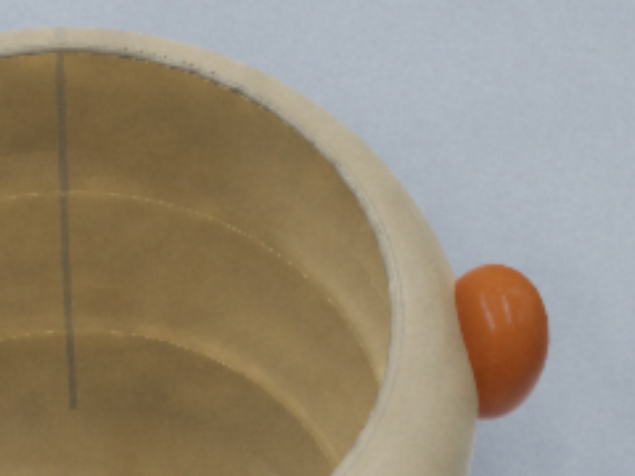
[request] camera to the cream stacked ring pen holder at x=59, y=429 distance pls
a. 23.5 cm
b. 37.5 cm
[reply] b.
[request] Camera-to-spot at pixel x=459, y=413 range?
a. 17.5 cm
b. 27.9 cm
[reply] b.
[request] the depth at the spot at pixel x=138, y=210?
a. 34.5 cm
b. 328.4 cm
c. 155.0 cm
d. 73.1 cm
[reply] a.
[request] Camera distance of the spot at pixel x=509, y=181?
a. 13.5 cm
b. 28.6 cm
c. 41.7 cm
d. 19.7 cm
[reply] c.
